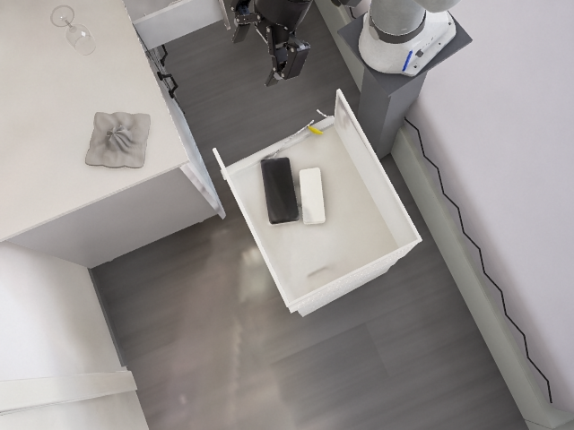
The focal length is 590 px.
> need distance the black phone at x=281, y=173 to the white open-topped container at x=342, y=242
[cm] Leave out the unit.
24
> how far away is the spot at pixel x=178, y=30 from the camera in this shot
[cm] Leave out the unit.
158
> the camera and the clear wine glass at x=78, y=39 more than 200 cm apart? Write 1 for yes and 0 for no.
0
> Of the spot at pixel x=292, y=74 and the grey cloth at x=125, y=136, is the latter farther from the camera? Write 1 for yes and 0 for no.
1
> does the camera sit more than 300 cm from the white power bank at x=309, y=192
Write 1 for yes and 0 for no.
0
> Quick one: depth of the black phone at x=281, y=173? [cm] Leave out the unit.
154
